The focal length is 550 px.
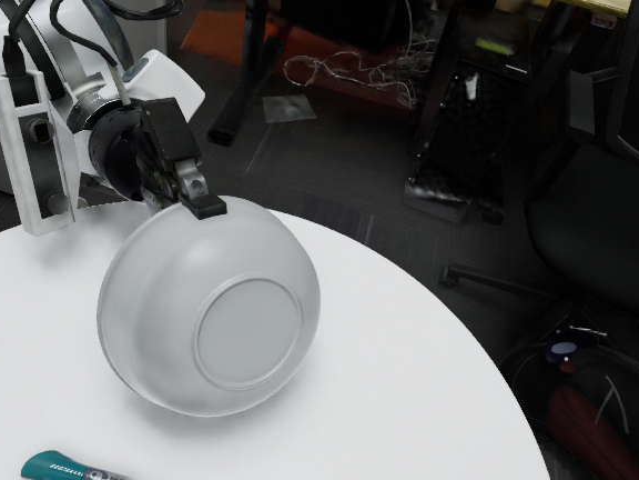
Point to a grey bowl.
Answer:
[194,329]

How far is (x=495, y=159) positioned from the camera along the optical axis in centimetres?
200.4

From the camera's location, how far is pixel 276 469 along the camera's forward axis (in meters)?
0.431

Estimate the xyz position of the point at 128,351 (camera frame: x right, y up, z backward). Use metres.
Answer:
(-0.125, -0.073, -0.368)

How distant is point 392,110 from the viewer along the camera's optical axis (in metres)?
2.172

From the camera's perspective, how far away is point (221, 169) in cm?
175.1

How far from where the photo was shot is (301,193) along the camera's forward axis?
5.720 ft

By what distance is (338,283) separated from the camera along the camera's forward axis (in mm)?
569

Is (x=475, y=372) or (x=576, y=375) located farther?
(x=576, y=375)

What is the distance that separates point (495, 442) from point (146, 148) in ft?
1.256

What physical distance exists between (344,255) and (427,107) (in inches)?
53.37

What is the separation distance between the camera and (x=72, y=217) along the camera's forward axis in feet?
1.651

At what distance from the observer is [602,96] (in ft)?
6.148

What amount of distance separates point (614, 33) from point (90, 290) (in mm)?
1886

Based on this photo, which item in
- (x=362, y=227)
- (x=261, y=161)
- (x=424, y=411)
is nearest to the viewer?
(x=424, y=411)

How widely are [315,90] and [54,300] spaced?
1.796 meters

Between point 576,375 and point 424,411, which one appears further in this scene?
point 576,375

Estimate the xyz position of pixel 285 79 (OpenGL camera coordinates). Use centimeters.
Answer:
(-13.2, 63.0, -217.6)
